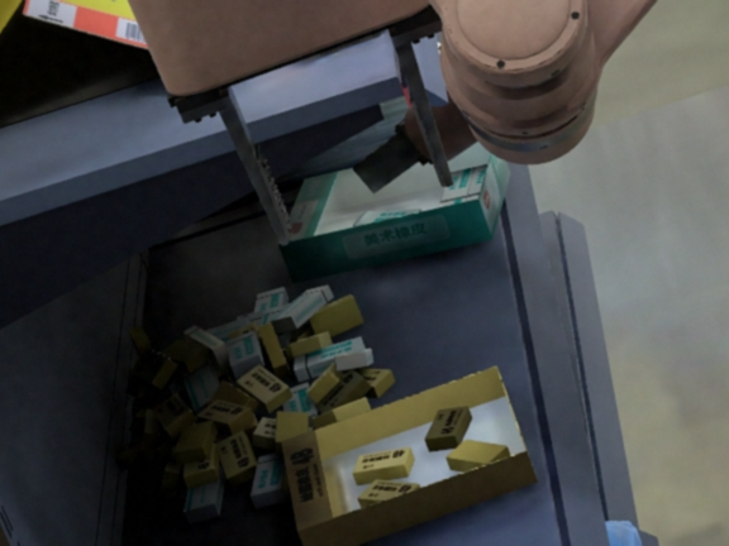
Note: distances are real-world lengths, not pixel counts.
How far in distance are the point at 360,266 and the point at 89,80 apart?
50.2 centimetres

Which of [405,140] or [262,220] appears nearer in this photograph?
[405,140]

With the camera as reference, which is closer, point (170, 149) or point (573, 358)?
point (170, 149)

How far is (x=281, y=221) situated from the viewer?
147.4 centimetres

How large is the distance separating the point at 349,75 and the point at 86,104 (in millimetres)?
184

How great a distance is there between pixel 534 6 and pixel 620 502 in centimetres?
126.9

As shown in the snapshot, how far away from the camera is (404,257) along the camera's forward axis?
2137mm

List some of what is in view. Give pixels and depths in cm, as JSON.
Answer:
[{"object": "yellow eraser", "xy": [332, 316], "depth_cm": 205.2}]

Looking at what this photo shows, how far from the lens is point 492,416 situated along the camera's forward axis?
6.130 ft

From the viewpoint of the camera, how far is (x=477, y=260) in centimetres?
209.4

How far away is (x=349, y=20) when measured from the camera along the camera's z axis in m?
1.418

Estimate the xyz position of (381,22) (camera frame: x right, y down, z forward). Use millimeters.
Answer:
(9, -127, 1420)

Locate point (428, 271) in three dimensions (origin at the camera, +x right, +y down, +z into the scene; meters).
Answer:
(0.048, -0.001, 2.107)

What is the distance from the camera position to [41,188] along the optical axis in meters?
1.554

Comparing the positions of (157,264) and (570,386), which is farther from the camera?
(157,264)

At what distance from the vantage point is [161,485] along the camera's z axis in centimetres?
191.1

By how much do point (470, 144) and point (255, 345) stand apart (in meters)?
0.213

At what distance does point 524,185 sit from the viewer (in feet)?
7.339
